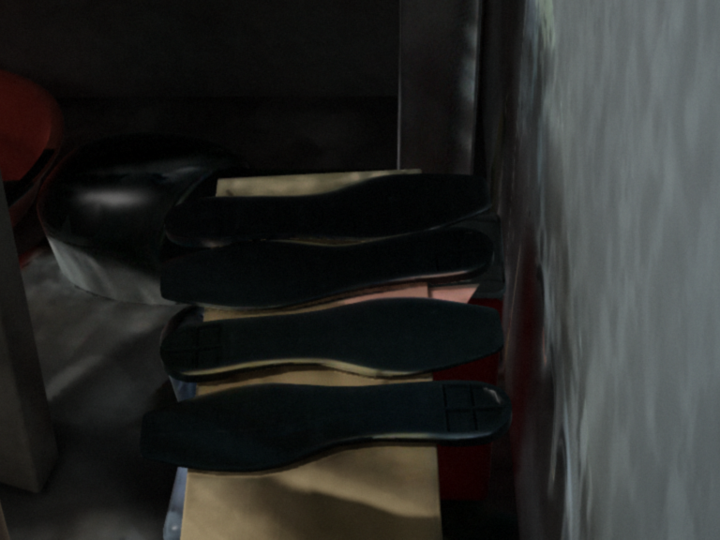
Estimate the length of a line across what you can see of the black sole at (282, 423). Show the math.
True span: about 24.4 cm
Edge pixels: (139, 441), (508, 397)
Span in the image = sqrt((508 - 139)^2 + (441 - 397)^2) = 372 px
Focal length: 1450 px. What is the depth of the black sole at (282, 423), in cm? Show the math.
Distance = focal length * true span / span in the image = 1450 * 24.4 / 372 = 95.1 cm
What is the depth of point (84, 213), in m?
1.432
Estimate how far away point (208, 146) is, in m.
1.460
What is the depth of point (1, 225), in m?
1.210
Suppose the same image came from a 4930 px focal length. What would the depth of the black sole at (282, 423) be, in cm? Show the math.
Distance = focal length * true span / span in the image = 4930 * 24.4 / 372 = 323.4 cm
